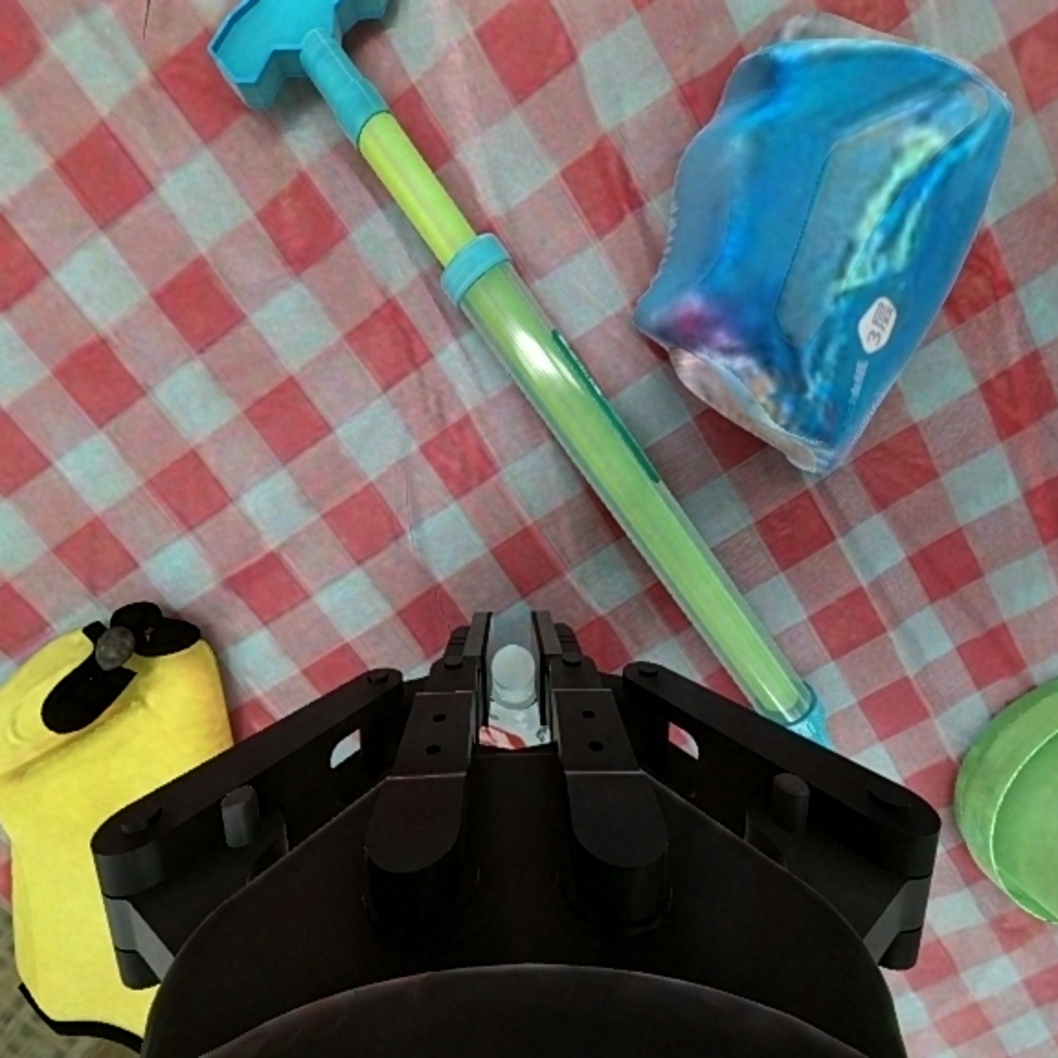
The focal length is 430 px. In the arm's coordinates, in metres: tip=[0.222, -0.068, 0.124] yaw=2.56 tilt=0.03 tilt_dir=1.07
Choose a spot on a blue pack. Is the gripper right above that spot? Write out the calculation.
Blue pack: at (884, 186)
Where the gripper would land: (510, 579)
Gap right in the image ≈ 0.131 m
Gap up in the image ≈ 0.152 m
Image right, in the arm's axes = (cos(yaw), sin(yaw)) = (cos(2.56), sin(2.56)) = (-0.836, 0.549)
Image up, in the arm's axes = (-sin(yaw), cos(yaw)) = (-0.549, -0.836)
Move = gap right · image right + gap up · image up = 0.131 · (-0.836, 0.549) + 0.152 · (-0.549, -0.836) = (-0.193, -0.055) m
Goal = tip + move = (0.222, -0.068) + (-0.193, -0.055) = (0.029, -0.123) m
Length of the move = √((-0.193)² + (-0.055)²) = 0.201 m
Lined up (within 0.02 m)? 0.201 ≥ 0.02, so no
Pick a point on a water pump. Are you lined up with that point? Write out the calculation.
Water pump: at (621, 476)
Where the gripper would land: (510, 579)
Gap right in the image ≈ 0.049 m
Gap up in the image ≈ 0.053 m
Image right, in the arm's axes = (cos(yaw), sin(yaw)) = (cos(2.56), sin(2.56)) = (-0.836, 0.549)
Image up, in the arm's axes = (-sin(yaw), cos(yaw)) = (-0.549, -0.836)
Move = gap right · image right + gap up · image up = 0.049 · (-0.836, 0.549) + 0.053 · (-0.549, -0.836) = (-0.070, -0.017) m
Goal = tip + move = (0.222, -0.068) + (-0.070, -0.017) = (0.152, -0.085) m
Length of the move = √((-0.070)² + (-0.017)²) = 0.072 m
Lined up (within 0.02 m)? 0.072 ≥ 0.02, so no
